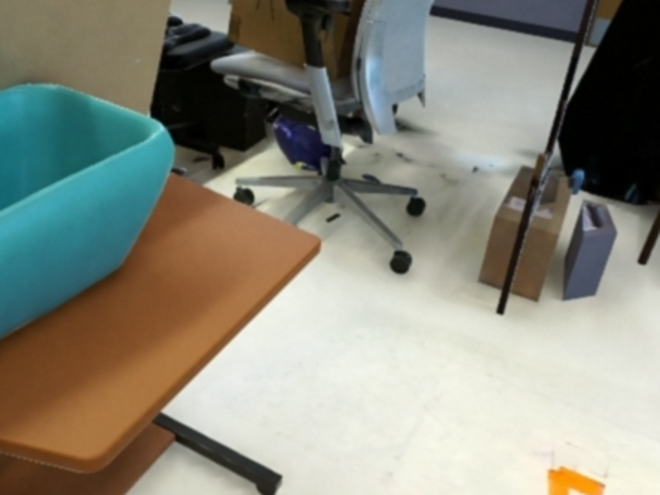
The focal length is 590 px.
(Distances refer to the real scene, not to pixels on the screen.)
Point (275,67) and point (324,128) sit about 23 centimeters from each other.
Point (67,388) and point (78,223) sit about 15 centimeters from each other.
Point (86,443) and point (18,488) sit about 72 centimeters from each other.
